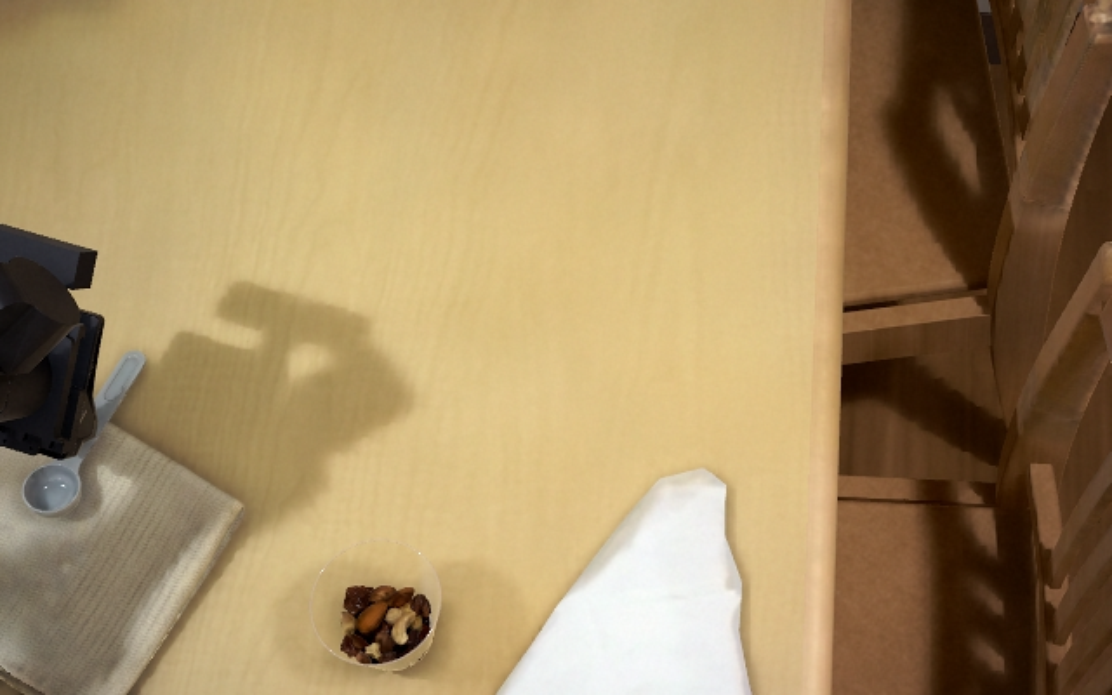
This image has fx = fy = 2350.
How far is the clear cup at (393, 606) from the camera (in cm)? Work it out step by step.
True size ≈ 9.0 cm
Edge pixels: (313, 590), (439, 615)
Size in pixels = √((439 - 313)² + (615 - 590)²) = 128 px
Distance = focal length × true size / size in pixels = 2350 × 9.0 / 128 = 165.2 cm
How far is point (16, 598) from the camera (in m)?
1.651
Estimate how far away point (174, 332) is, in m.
1.737
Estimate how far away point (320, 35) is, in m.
1.831
